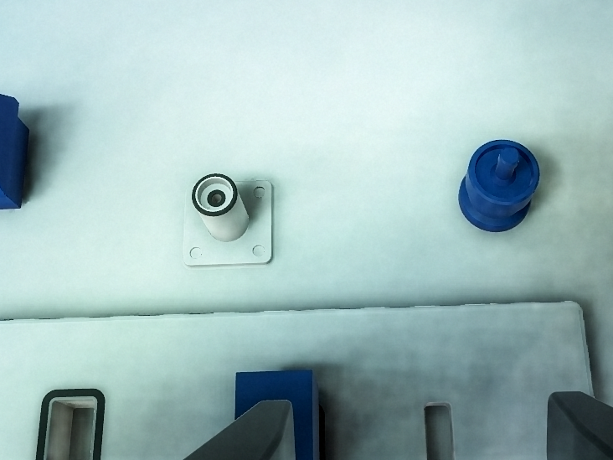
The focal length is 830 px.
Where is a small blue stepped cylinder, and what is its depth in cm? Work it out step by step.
Location: (481, 199)
Endpoints: (483, 230), (513, 141)
Apparent size = sqrt((513 - 483)**2 + (230 - 141)**2) = 94 px
Actual size ~ 1.9 cm
Depth = focal length * actual size / apparent size = 830 * 1.9 / 94 = 16.8 cm
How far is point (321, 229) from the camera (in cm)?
16.6
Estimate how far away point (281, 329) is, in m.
0.150
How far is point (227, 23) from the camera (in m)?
0.185
